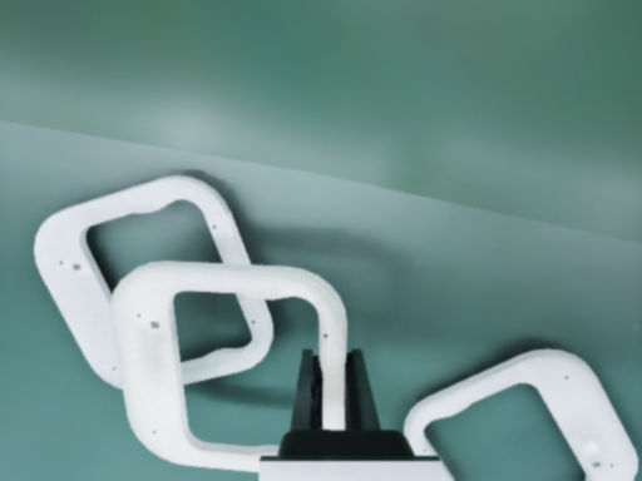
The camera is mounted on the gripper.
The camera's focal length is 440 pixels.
**I'd like the distance from the camera to the spot at pixel [167, 392].
1: 319 mm
2: 177 mm**
2

**Estimate how far from the lens the spot at pixel [416, 113] is.
1: 117 mm
2: 55 mm
3: 80 mm
4: 171 mm**
4

**how far is it the spot at pixel [416, 113] to the spot at pixel [321, 371]
1: 104 mm
2: 406 mm
3: 205 mm
4: 52 mm**
1

**What is the Euclidean distance between the spot at pixel [123, 186] and the spot at pixel [112, 103]?**
34 mm

**How far is the spot at pixel [167, 392] away from the spot at pixel [375, 148]?
1: 128 mm
2: 214 mm**
1

**Depth to the spot at pixel [375, 148], please.
1: 177 mm
2: 254 mm**
1

**distance from camera to the spot at pixel [123, 186]?
1: 265 mm
2: 188 mm**
2

